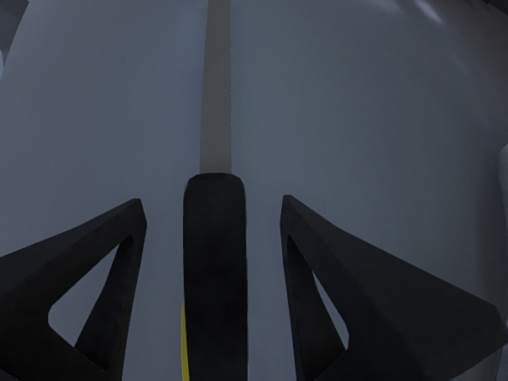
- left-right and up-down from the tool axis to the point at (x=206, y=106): Left by 0.3 cm, then up by 3.0 cm
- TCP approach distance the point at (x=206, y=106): 3.5 cm
